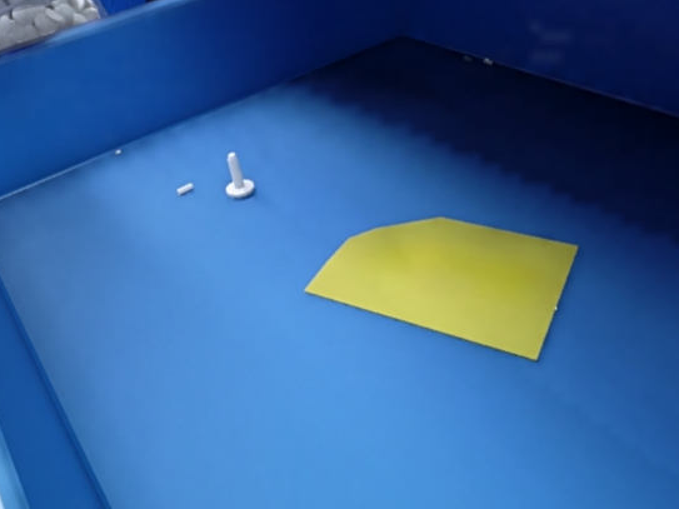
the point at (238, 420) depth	22 centimeters
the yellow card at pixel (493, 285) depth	26 centimeters
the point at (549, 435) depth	20 centimeters
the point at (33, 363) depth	25 centimeters
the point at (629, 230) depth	28 centimeters
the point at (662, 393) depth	21 centimeters
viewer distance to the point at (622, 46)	36 centimeters
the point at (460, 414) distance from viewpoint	21 centimeters
